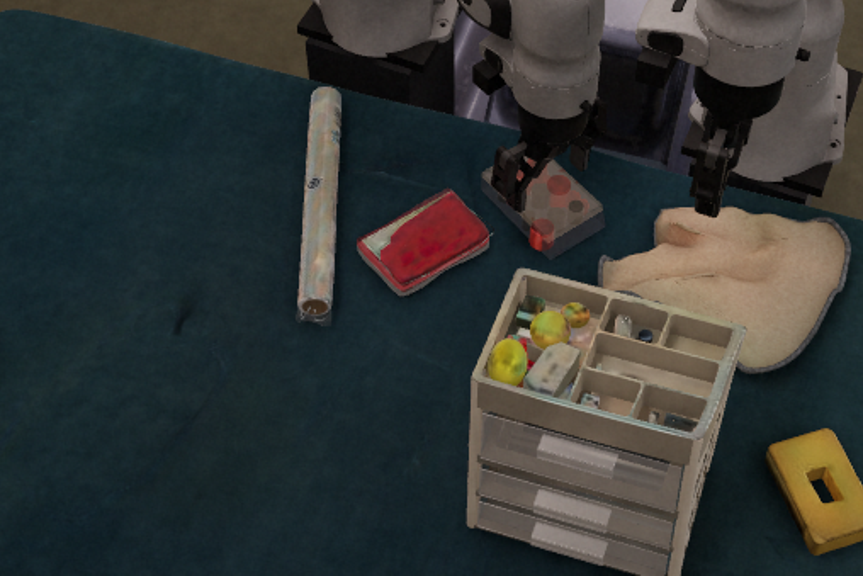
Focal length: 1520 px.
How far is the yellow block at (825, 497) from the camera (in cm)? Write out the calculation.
Physical size ≈ 11.7 cm
Endpoints: (795, 436), (849, 545)
Apparent size = √((849 − 795)² + (545 − 436)²) = 122 px
Distance from the camera = focal length × physical size / apparent size = 1520 × 11.7 / 122 = 145.8 cm
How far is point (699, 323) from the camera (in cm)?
133.7
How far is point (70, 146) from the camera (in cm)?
174.9
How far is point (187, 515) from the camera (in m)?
1.458
